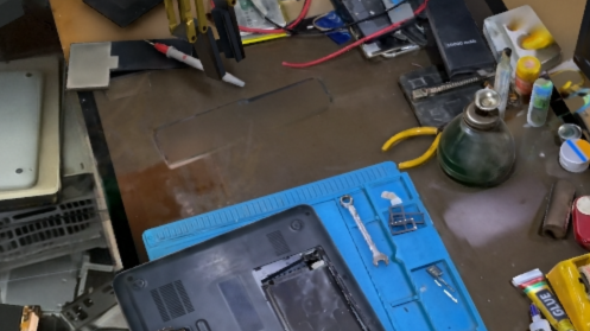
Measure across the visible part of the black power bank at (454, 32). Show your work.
Physical size ≈ 5.2 cm
Opposite edges: (435, 40), (477, 25)
Apparent size = sqrt((477 - 435)^2 + (40 - 25)^2) = 45 px
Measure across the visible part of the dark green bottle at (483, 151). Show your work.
Physical size ≈ 8.6 cm
Opposite edges: (437, 146), (515, 155)
Apparent size = sqrt((515 - 437)^2 + (155 - 146)^2) = 79 px
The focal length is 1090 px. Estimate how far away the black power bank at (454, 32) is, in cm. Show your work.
Distance = focal length * physical size / apparent size = 1090 * 5.2 / 45 = 126.0 cm
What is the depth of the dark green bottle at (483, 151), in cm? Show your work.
Distance = focal length * physical size / apparent size = 1090 * 8.6 / 79 = 118.7 cm
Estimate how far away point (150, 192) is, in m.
1.225
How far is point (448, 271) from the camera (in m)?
1.150
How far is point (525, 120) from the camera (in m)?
1.272
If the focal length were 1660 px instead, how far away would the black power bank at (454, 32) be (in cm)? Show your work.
Distance = focal length * physical size / apparent size = 1660 * 5.2 / 45 = 191.8 cm
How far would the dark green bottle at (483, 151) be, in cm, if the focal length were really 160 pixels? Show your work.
Distance = focal length * physical size / apparent size = 160 * 8.6 / 79 = 17.4 cm
